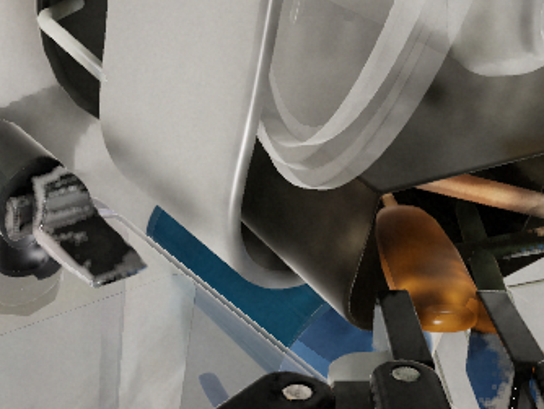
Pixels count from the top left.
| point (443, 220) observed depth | 299 millimeters |
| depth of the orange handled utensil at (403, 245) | 188 millimeters |
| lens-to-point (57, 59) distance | 284 millimeters |
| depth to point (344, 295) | 198 millimeters |
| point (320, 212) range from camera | 200 millimeters |
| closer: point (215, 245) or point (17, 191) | point (215, 245) |
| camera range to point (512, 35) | 223 millimeters |
